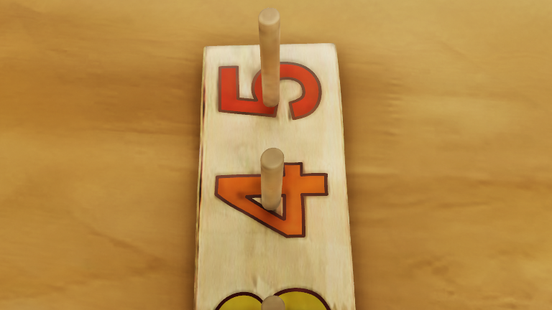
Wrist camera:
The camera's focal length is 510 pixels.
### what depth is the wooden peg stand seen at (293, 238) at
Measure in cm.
18.1 centimeters

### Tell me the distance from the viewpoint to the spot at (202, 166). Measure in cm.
19.1 centimeters

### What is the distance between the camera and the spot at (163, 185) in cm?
20.2 centimeters

